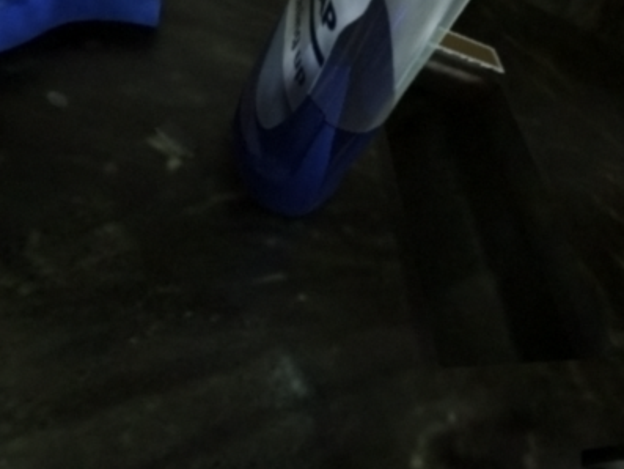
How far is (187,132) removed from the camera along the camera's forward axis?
0.676 ft

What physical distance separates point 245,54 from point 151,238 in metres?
0.128

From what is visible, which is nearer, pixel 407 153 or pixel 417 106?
pixel 417 106

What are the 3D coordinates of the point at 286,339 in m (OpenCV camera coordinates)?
(-0.008, 0.041, 0.178)

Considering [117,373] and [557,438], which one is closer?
[117,373]

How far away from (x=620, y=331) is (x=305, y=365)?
21.6cm

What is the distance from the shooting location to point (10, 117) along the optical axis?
17.9cm

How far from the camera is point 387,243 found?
0.220 metres

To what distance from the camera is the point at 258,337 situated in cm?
17.4

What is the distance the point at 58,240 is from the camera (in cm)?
16.5

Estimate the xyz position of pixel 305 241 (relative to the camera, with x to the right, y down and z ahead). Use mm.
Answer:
(-1, 2, 202)

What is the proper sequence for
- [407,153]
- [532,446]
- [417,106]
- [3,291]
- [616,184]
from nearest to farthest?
[3,291] < [532,446] < [616,184] < [417,106] < [407,153]

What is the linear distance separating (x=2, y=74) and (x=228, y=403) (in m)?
0.158

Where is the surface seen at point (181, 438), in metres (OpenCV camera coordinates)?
(-0.040, 0.064, 0.150)

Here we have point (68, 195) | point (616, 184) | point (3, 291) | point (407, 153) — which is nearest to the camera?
point (3, 291)

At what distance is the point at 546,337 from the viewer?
36.1 cm

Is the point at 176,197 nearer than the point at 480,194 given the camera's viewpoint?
Yes

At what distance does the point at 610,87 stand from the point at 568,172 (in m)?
0.232

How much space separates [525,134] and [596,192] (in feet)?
0.253

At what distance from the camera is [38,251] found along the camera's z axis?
0.161 m

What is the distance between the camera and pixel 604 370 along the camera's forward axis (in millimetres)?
237

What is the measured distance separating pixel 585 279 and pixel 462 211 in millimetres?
208

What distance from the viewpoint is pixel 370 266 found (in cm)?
20.9
